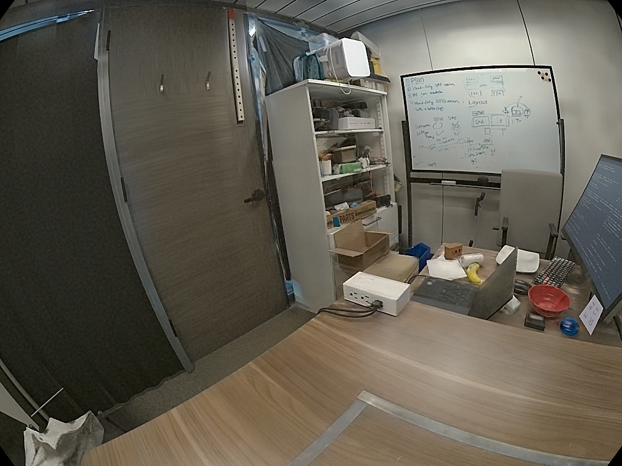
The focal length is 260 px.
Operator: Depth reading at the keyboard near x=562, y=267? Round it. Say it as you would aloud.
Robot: seventy-two centimetres
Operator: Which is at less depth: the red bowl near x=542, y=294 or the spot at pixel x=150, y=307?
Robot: the red bowl near x=542, y=294
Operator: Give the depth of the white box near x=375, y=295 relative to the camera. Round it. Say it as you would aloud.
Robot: fifty-two centimetres
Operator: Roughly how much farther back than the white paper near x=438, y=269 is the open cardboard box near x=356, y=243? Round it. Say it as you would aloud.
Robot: eighty-one centimetres
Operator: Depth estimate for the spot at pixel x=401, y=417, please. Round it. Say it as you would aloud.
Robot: twenty-nine centimetres
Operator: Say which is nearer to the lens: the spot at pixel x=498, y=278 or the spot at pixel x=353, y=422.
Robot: the spot at pixel x=353, y=422
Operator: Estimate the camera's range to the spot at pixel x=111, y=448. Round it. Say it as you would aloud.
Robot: twenty-two centimetres
